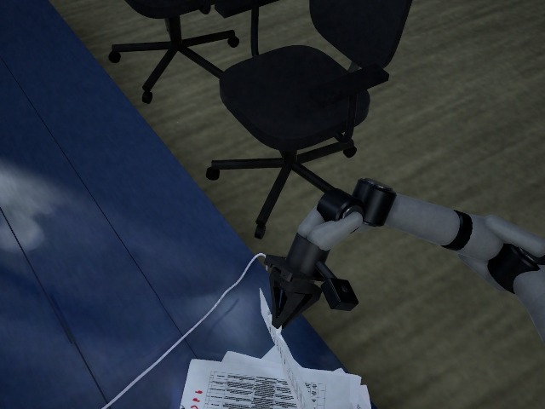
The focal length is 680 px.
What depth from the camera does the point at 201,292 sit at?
1.523 m

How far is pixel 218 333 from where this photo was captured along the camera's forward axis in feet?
4.765

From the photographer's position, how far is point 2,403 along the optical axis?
133.4 cm

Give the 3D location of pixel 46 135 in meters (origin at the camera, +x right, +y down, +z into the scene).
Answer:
(-0.619, -0.190, 1.868)

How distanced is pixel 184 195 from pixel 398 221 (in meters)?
0.794

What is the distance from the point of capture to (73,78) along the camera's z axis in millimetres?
2041

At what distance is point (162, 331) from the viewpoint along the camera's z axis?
4.764 feet

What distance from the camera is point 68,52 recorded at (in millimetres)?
2132

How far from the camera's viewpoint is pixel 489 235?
3.597ft

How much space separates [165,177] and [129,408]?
63.8 cm

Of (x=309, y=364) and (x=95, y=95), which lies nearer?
(x=309, y=364)

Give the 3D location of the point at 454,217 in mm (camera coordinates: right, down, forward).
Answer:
(288, 21, 1080)

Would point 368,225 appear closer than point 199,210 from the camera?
Yes

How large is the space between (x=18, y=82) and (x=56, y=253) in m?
0.692

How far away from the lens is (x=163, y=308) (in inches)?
58.73

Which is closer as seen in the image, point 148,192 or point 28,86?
point 148,192

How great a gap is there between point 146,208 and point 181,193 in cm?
9.7

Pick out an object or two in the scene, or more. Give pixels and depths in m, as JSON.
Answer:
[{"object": "white table sheet", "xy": [294, 378], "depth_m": 1.045}]
